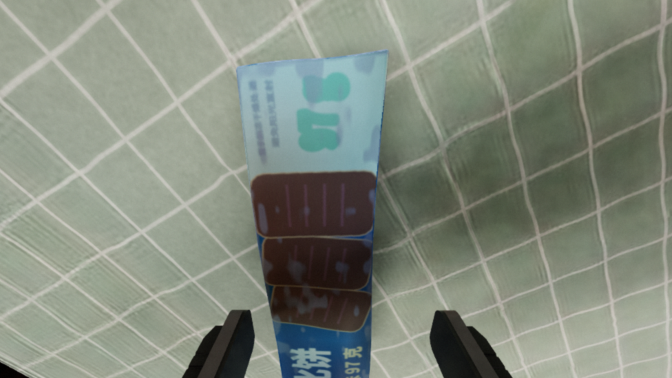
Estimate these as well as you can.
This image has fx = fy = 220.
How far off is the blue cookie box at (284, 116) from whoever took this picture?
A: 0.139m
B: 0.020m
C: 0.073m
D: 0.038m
C
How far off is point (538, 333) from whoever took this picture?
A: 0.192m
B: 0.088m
A
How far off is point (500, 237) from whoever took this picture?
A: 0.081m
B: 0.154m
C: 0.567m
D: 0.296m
B
